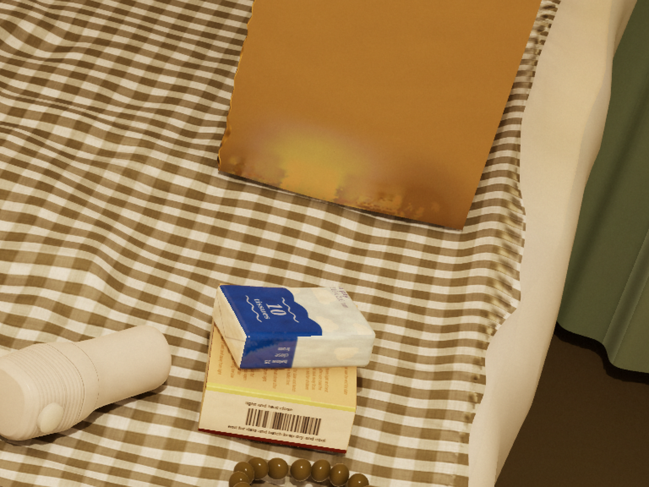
Q1. Can you estimate how far point (499, 319) is from the blue-white pocket tissue pack seen at (302, 317)? Use meters.
A1. 0.2

Q2. Can you estimate how far the brown bead bracelet seen at (323, 466) is from the off-white ribbed cylinder seen at (102, 375)? Use meters.
A2. 0.1

Q3. Can you estimate how far point (450, 113) is from the tan medicine carton seen at (297, 418)? Use meters.
A3. 0.3

Q4. Can you estimate how far point (199, 227) is from point (219, 145)? Use meters.
A4. 0.1

Q5. Do you think the blue-white pocket tissue pack seen at (302, 317) or point (219, 145) is closer to the camera?
A5. blue-white pocket tissue pack seen at (302, 317)

